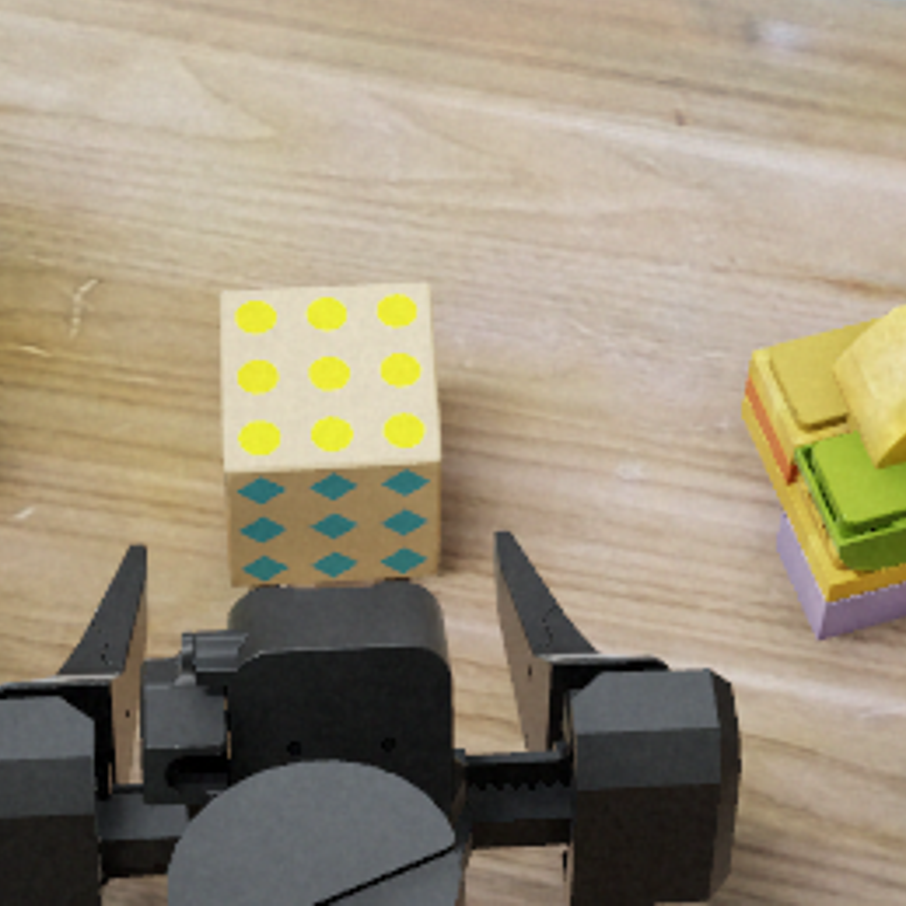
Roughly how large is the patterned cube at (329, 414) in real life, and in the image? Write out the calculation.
Physical size ~ 7.9 cm
Endpoints: (324, 287), (337, 580)
Size in the image = sqrt((337 - 324)**2 + (580 - 287)**2) = 293 px
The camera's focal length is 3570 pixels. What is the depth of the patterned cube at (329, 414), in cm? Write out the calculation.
Depth = focal length * physical size / size in the image = 3570 * 7.9 / 293 = 96.3 cm
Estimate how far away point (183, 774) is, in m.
0.77
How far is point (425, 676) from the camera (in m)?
0.77
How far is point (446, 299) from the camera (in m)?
1.01
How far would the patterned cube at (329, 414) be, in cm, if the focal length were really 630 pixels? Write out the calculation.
Depth = focal length * physical size / size in the image = 630 * 7.9 / 293 = 17.0 cm
